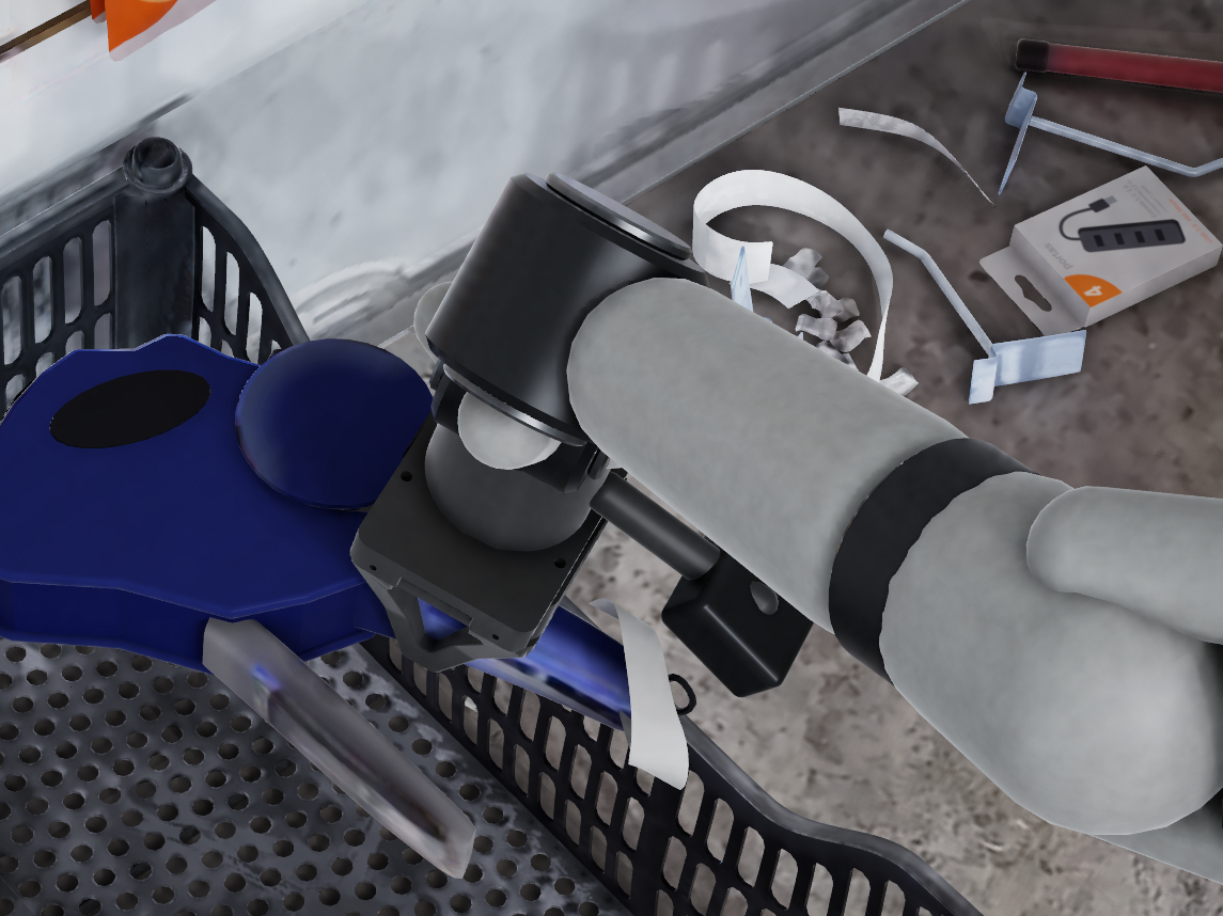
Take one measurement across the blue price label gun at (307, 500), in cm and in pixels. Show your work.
Actual span ≈ 13.5 cm
Opposite edges: (216, 676), (385, 350)
Span in the image = √((385 - 216)² + (676 - 350)²) = 367 px
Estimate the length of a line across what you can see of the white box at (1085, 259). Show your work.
Actual span ≈ 10.0 cm
Opposite edges: (1008, 296), (1189, 210)
Span in the image = √((1189 - 1008)² + (296 - 210)²) = 200 px
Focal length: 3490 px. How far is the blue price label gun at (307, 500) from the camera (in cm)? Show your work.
Depth = focal length · actual span / span in the image = 3490 · 13.5 / 367 = 128.4 cm
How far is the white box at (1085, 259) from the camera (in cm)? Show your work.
Depth = focal length · actual span / span in the image = 3490 · 10.0 / 200 = 174.5 cm
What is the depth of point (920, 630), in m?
0.835
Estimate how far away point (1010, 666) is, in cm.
80.9
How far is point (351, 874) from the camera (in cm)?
140.3
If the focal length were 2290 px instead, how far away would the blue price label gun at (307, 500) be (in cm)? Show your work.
Depth = focal length · actual span / span in the image = 2290 · 13.5 / 367 = 84.2 cm
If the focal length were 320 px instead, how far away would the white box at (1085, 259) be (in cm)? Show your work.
Depth = focal length · actual span / span in the image = 320 · 10.0 / 200 = 16.0 cm
